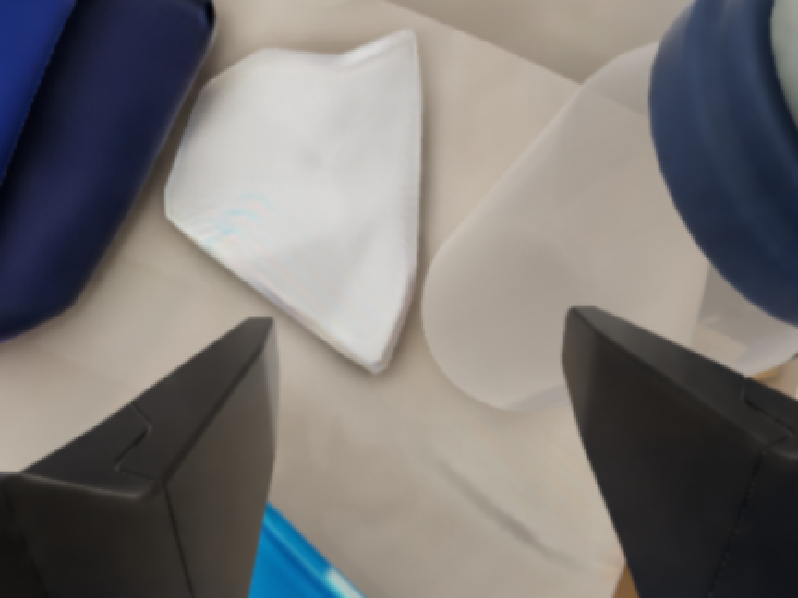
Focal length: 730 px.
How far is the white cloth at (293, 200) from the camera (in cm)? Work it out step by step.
Actual size ≈ 10.4 cm
Edges: (164, 200), (419, 200)
Size in the image = 419 - 164 = 255 px
Depth = focal length · actual size / size in the image = 730 · 10.4 / 255 = 29.8 cm
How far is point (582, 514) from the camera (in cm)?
29.4
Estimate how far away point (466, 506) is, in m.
0.289
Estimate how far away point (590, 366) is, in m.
0.097
